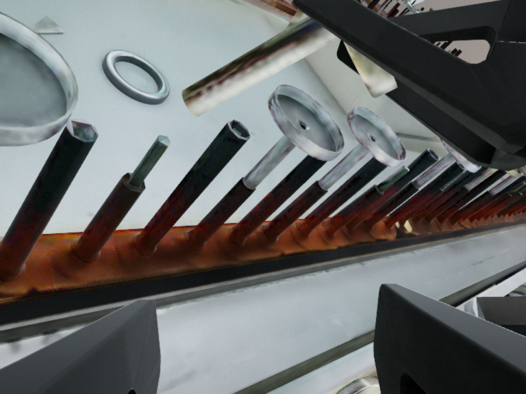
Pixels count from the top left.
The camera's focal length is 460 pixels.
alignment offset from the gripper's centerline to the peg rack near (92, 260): left by 4.9 in; down by 4.5 in
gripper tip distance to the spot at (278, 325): 15.5 in
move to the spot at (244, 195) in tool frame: left by 0.6 in; down by 3.3 in; forward by 10.9 in
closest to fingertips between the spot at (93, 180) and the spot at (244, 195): the spot at (244, 195)
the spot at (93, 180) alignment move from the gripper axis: left by 6.2 in; down by 3.6 in
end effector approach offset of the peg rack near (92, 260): 9.0 in
